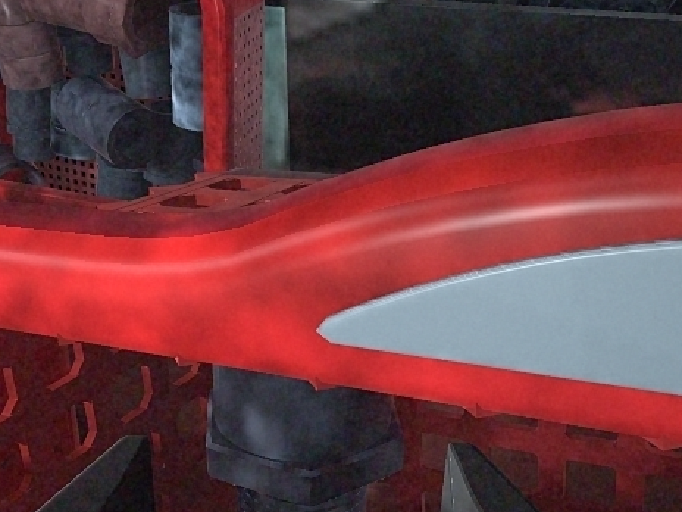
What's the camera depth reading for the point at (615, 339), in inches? 2.3 inches
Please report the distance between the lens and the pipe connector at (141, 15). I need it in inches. 23.0 inches
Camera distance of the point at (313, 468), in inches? 5.4 inches
